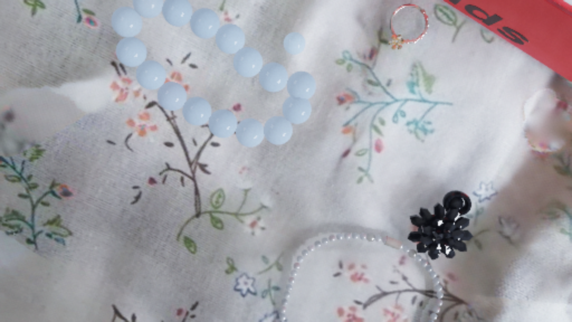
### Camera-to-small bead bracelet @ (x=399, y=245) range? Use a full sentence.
In this image, the depth of the small bead bracelet @ (x=399, y=245) is roughly 7.8 inches.

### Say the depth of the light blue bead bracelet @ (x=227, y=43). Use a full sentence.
From the viewpoint of this photo, the light blue bead bracelet @ (x=227, y=43) is 7.2 inches away.

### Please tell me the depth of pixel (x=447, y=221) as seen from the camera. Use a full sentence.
The camera sees pixel (x=447, y=221) at a depth of 7.5 inches.

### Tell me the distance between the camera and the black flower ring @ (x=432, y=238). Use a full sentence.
Looking through the camera, the black flower ring @ (x=432, y=238) is about 7.5 inches away.

